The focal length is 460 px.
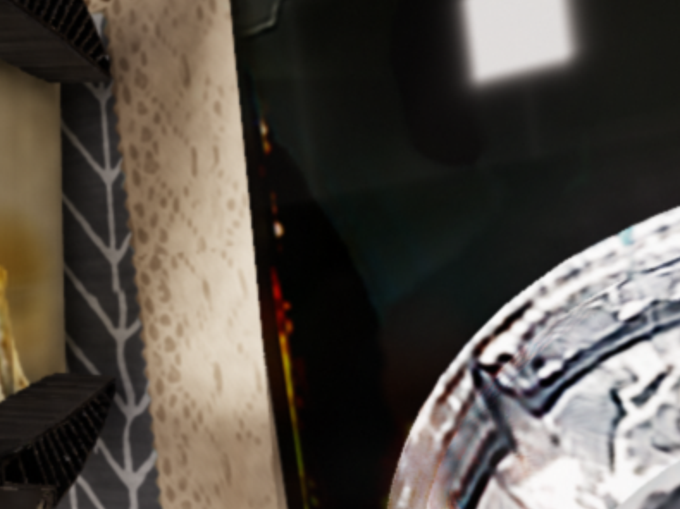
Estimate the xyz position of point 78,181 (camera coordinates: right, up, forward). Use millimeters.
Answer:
(-100, 28, 166)

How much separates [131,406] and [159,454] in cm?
2.1

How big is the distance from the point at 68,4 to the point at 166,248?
7.9cm

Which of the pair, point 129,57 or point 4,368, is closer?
point 4,368

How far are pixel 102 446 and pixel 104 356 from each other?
3.6cm

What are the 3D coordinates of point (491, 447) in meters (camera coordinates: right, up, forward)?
(0.042, -0.056, 0.135)

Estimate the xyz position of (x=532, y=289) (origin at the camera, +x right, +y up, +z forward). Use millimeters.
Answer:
(48, -9, 124)

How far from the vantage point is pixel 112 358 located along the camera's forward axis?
0.17 m

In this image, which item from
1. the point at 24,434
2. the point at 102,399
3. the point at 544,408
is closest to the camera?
the point at 24,434

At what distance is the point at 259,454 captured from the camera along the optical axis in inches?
5.82

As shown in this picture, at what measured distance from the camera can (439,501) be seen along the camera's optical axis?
0.13m

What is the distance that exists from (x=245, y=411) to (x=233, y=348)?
22 mm

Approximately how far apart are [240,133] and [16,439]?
4.25 inches

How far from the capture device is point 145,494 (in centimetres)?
16.4

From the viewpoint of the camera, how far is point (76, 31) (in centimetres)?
13.5

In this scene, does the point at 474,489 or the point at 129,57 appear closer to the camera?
the point at 474,489

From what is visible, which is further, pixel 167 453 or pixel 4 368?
pixel 167 453

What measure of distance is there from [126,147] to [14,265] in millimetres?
56

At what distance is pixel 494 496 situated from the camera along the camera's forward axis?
136 mm

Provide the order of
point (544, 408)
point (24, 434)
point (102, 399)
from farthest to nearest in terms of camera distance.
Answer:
point (102, 399)
point (544, 408)
point (24, 434)

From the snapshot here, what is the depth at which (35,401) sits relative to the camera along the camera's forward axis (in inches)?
5.26

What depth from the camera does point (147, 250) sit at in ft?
0.53

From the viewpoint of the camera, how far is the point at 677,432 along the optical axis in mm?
126
